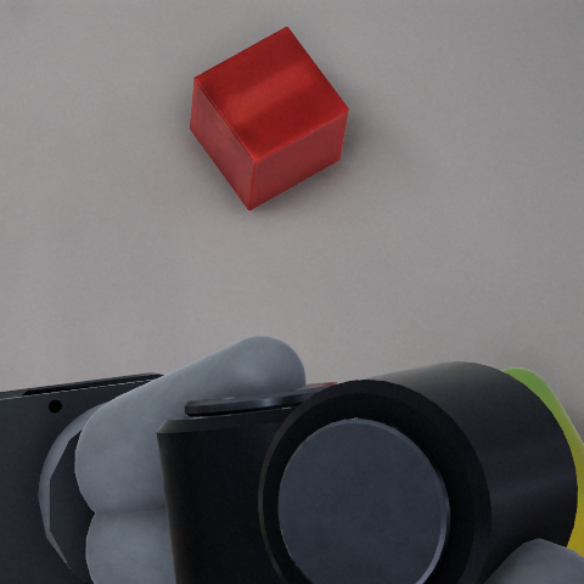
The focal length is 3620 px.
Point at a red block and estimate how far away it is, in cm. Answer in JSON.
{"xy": [274, 83], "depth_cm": 125.4}
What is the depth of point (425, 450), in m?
0.868
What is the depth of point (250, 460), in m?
0.925
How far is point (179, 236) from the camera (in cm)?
127.1
